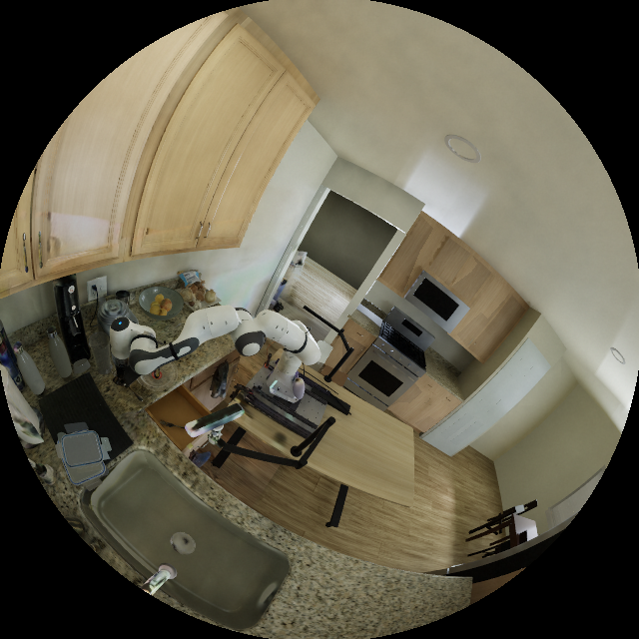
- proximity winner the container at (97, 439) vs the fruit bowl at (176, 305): The container.
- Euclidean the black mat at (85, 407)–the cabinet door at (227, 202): 113 centimetres.
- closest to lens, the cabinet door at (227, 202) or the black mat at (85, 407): The black mat.
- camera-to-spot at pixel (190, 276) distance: 134 centimetres.
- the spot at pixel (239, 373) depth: 225 centimetres.
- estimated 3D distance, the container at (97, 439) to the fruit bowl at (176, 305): 94 centimetres.
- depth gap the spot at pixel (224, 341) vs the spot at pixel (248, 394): 19 centimetres.
